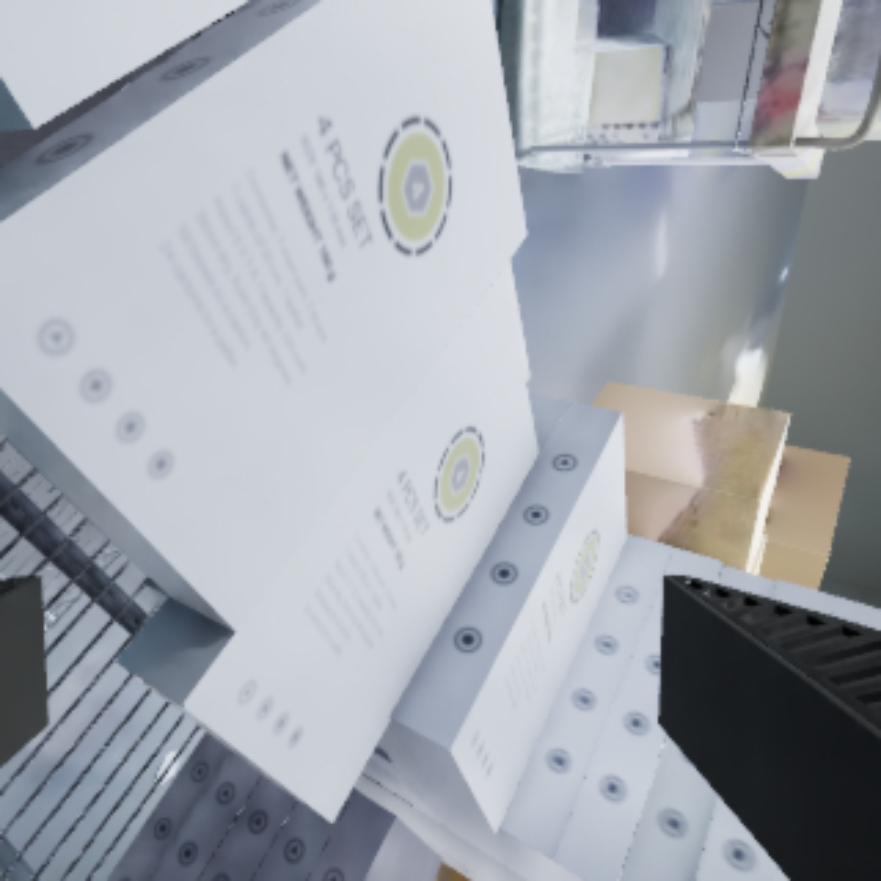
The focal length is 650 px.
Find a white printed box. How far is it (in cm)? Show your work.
Location: (535, 596)
Edges: (436, 789), (605, 409)
Size in pixels = √((605 − 436)² + (789 − 409)²) = 416 px
Actual size ≈ 20.2 cm
Depth = focal length × actual size ÷ size in pixels = 650 × 20.2 ÷ 416 = 31.6 cm
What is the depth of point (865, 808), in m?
0.065
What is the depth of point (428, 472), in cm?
24.4
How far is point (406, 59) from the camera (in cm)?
18.2
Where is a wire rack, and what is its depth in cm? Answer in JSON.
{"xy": [28, 516], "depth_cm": 30.5}
